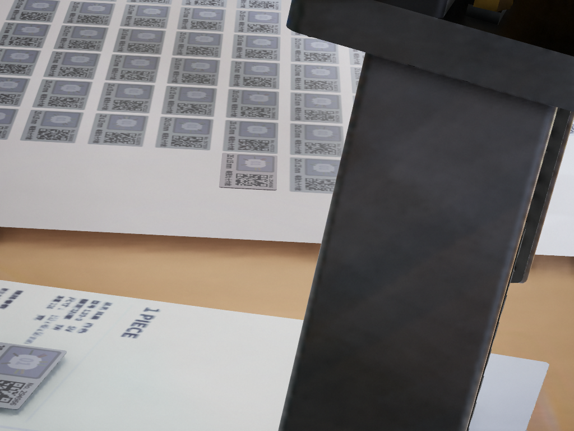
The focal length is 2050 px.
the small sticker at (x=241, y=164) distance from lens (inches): 21.3
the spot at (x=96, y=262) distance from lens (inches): 19.2
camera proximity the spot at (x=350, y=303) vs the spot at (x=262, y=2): spot at (x=350, y=303)
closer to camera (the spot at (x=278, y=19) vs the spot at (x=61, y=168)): spot at (x=61, y=168)
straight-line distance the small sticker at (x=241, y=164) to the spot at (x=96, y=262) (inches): 2.7
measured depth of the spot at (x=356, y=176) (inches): 10.0
